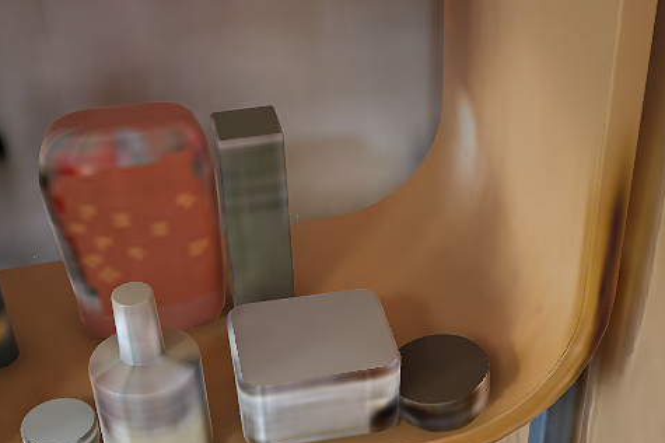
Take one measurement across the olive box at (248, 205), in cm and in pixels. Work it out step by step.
True size ≈ 4.1 cm
Edges: (221, 209), (288, 201)
Apparent size = √((288 − 221)² + (209 − 201)²) = 67 px
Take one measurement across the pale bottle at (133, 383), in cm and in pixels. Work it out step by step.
True size ≈ 5.8 cm
Edges: (93, 392), (202, 370)
Apparent size = √((202 − 93)² + (392 − 370)²) = 111 px
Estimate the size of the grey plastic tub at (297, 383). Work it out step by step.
True size ≈ 9.2 cm
Edges: (235, 379), (400, 355)
Apparent size = √((400 − 235)² + (379 − 355)²) = 167 px
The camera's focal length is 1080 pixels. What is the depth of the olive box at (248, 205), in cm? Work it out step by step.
Depth = focal length × true size ÷ apparent size = 1080 × 4.1 ÷ 67 = 66.1 cm
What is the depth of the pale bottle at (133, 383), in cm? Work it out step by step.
Depth = focal length × true size ÷ apparent size = 1080 × 5.8 ÷ 111 = 56.4 cm
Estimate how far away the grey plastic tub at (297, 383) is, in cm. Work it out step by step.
Depth = focal length × true size ÷ apparent size = 1080 × 9.2 ÷ 167 = 59.5 cm
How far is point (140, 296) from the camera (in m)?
0.546
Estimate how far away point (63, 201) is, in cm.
62.9
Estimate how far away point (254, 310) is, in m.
0.634
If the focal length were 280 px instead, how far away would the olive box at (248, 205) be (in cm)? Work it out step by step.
Depth = focal length × true size ÷ apparent size = 280 × 4.1 ÷ 67 = 17.1 cm
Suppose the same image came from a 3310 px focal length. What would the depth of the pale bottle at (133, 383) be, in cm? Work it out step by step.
Depth = focal length × true size ÷ apparent size = 3310 × 5.8 ÷ 111 = 173.0 cm
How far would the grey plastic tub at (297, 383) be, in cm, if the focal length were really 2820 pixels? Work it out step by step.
Depth = focal length × true size ÷ apparent size = 2820 × 9.2 ÷ 167 = 155.4 cm
